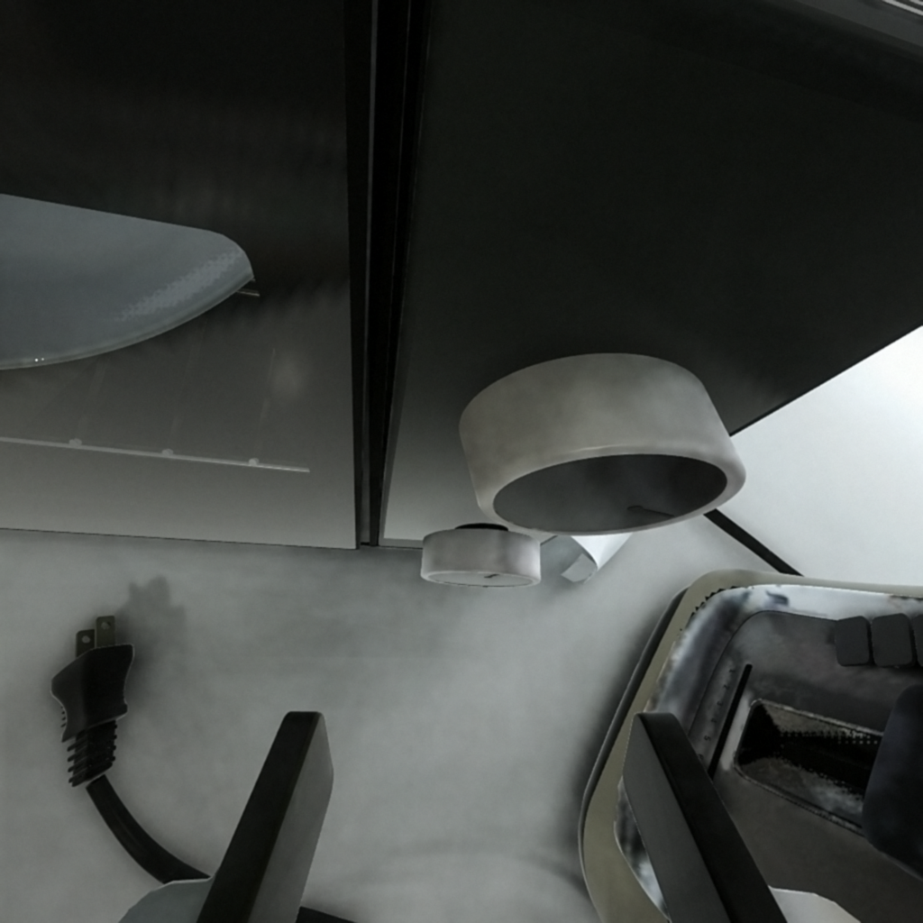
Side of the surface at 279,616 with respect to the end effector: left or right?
left
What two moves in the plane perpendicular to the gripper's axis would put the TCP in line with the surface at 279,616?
8.8 cm left, 5.2 cm down
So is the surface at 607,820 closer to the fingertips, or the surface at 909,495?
the surface at 607,820
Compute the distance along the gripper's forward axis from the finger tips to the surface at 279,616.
around 9.3 cm
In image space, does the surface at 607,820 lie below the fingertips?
yes
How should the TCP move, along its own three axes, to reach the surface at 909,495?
30.5 cm right, 4.0 cm down, 20.1 cm forward
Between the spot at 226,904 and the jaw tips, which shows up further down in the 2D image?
the spot at 226,904
